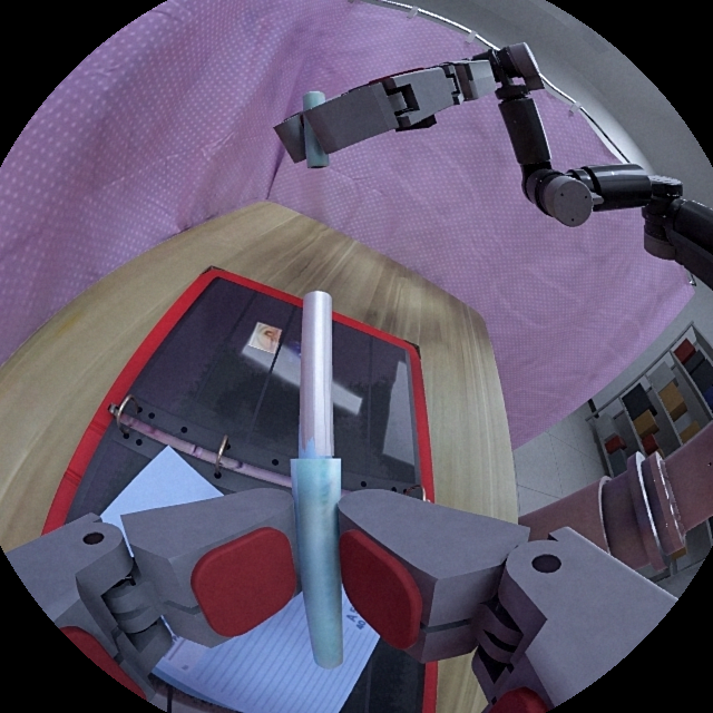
Operator: closer one? pixel [103, 295] / the light blue pen near [312, 540]
Robot: The light blue pen near [312, 540]
Operator: closer one? pixel [293, 514] / pixel [163, 442]
Robot: Pixel [293, 514]
Operator: closer one? pixel [261, 625] / pixel [320, 245]
Robot: Pixel [261, 625]
Operator: closer one? pixel [215, 373] / pixel [341, 519]
Robot: Pixel [341, 519]
Operator: In three-dimensional space, how far apart are pixel [261, 625] and the light blue pen near [312, 540]? I need it in centimetres.
Robot: 13.5 cm
